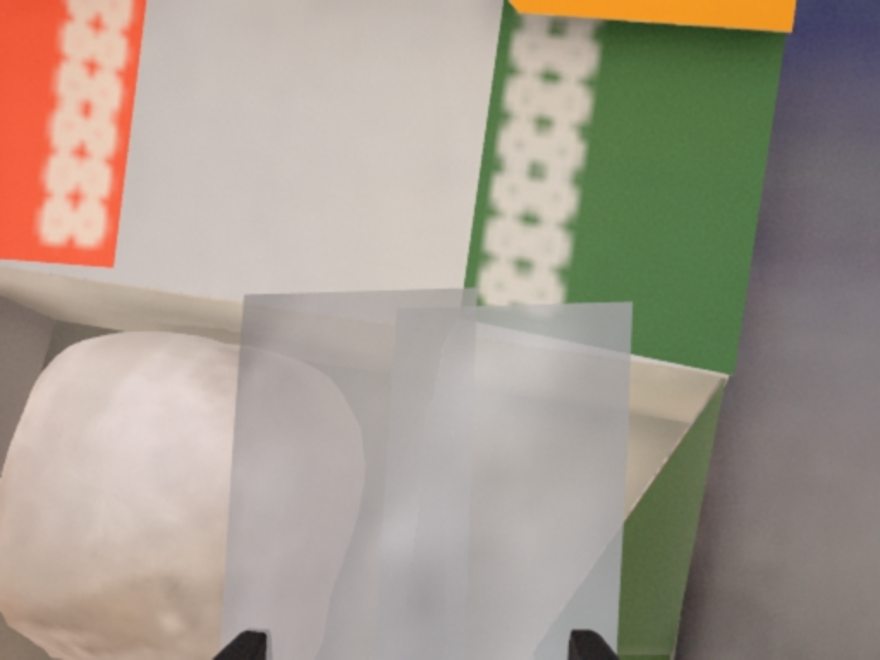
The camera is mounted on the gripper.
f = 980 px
the spot at pixel column 566, row 117 left/right of gripper:
right
the spot at pixel column 695, row 274 left or right of hand:
right
side offset from the fingertips to the spot at pixel column 623, row 626 (meters; use signs: + is left):
-0.037
lens-to-spot at pixel column 623, row 626 distance (meters):
0.191
